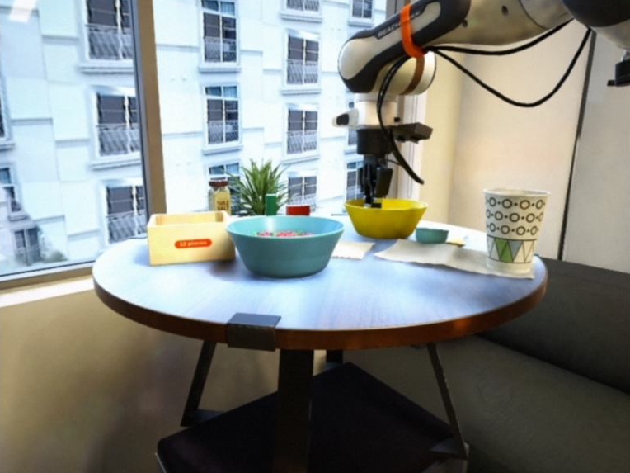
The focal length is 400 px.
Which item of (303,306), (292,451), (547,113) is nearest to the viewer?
(303,306)

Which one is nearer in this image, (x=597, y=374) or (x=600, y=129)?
(x=597, y=374)

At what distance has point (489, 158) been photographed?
2.049 m

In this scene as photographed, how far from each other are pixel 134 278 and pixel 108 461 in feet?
3.327

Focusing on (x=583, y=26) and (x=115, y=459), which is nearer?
(x=115, y=459)

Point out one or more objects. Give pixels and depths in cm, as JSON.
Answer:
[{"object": "white paper towel", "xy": [410, 250], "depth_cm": 70.0}, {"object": "white napkin", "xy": [348, 250], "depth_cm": 70.4}, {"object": "patterned paper cup", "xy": [509, 230], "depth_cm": 56.0}, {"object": "potted green plant", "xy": [258, 187], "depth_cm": 144.7}, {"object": "yellow bowl", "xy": [406, 216], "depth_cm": 77.4}, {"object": "cream wooden box", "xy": [169, 234], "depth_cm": 61.2}]

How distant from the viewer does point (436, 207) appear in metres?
2.162

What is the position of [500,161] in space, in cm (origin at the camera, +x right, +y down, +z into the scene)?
(92.8, -37.6, 201.0)

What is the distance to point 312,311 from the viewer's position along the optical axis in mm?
443

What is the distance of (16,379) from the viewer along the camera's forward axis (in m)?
1.042

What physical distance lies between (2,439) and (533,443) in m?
1.474

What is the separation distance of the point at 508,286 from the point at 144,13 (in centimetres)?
125.2

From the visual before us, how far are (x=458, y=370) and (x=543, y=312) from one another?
0.429 meters

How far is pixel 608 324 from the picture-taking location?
1.459m

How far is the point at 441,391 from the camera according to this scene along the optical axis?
0.772 meters

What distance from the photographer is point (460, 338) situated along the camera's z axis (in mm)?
1823

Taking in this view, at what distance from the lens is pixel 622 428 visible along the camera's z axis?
1.255m

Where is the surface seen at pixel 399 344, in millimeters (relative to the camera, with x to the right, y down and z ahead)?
(87, 111, 411)
